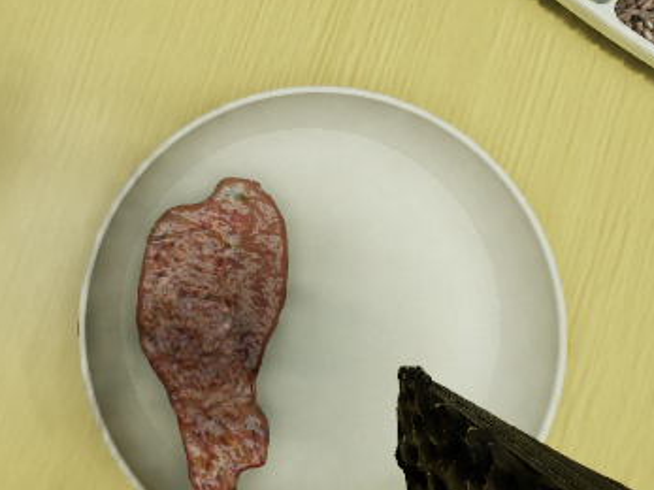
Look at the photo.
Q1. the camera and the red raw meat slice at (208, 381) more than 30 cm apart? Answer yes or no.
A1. No.

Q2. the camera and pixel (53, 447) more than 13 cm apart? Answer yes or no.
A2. Yes.

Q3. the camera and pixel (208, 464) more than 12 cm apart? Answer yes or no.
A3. Yes.

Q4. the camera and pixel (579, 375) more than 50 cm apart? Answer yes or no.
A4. No.

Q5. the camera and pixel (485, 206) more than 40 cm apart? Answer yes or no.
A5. No.

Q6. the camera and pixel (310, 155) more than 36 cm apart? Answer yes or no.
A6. No.

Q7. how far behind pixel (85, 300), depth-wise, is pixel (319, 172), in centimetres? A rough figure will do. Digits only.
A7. 6

